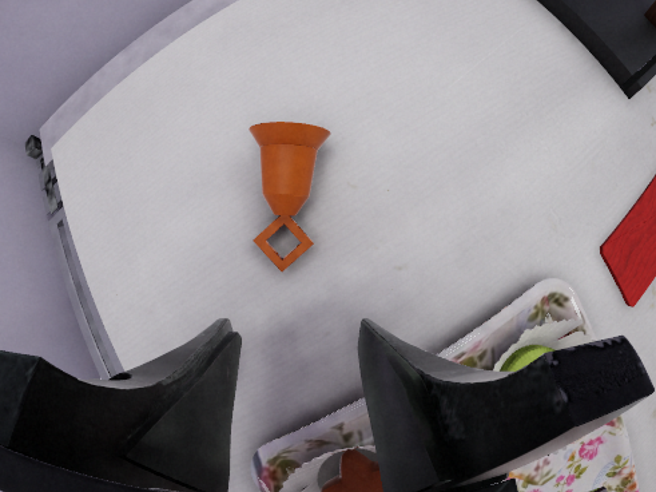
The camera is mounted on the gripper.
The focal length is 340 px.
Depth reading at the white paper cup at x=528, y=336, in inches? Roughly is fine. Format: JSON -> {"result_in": 6}
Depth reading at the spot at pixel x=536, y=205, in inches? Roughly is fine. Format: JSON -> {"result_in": 7}
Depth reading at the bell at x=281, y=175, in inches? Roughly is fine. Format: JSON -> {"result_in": 7}
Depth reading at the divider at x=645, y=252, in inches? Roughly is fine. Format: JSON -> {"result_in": 6}
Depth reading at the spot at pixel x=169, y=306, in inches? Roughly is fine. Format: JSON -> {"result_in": 8}
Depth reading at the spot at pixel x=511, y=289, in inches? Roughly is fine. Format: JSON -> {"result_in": 7}
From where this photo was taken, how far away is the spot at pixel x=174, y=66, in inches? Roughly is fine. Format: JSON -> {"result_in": 9}
